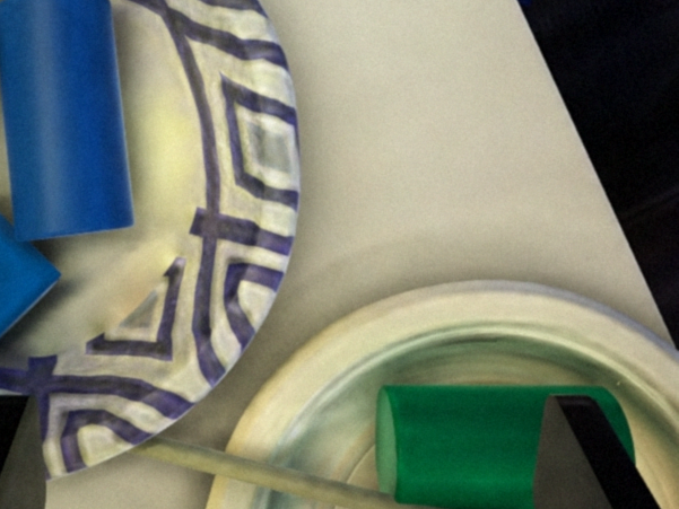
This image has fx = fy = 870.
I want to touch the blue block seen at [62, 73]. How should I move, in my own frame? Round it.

left: 2 inches, up: 1 inch, forward: 3 inches

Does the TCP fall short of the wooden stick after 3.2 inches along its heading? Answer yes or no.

no

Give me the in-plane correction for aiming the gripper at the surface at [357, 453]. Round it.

right: 1 inch, down: 3 inches

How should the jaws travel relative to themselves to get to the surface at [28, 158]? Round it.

left: 2 inches, up: 0 inches, forward: 3 inches

